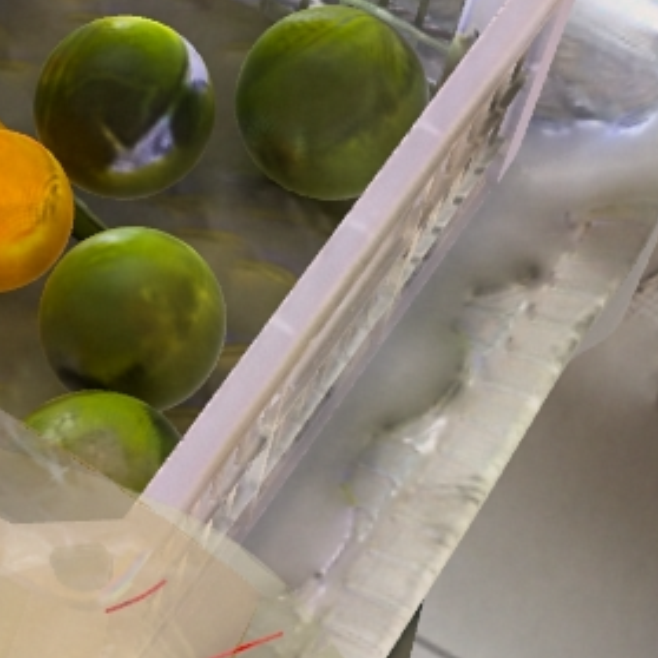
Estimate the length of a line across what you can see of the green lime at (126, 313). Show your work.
Real span ≈ 5.7 cm
Endpoints: (43, 295), (223, 335)
Span in pixels = sqrt((223 - 43)^2 + (335 - 295)^2) = 184 px
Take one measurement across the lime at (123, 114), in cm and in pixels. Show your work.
Real span ≈ 5.9 cm
Endpoints: (123, 16), (123, 199)
Span in pixels = 199 - 16 = 183 px
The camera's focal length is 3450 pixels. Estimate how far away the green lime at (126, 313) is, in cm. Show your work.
Distance = focal length * real span / span in pixels = 3450 * 5.7 / 184 = 106.9 cm
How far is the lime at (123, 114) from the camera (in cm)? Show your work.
Distance = focal length * real span / span in pixels = 3450 * 5.9 / 183 = 111.2 cm
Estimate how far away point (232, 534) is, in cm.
106.1
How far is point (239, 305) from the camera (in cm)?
111.3
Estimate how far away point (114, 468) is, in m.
1.007
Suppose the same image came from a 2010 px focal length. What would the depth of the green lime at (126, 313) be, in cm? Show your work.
Distance = focal length * real span / span in pixels = 2010 * 5.7 / 184 = 62.3 cm
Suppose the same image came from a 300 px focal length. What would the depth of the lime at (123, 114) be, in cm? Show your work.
Distance = focal length * real span / span in pixels = 300 * 5.9 / 183 = 9.7 cm
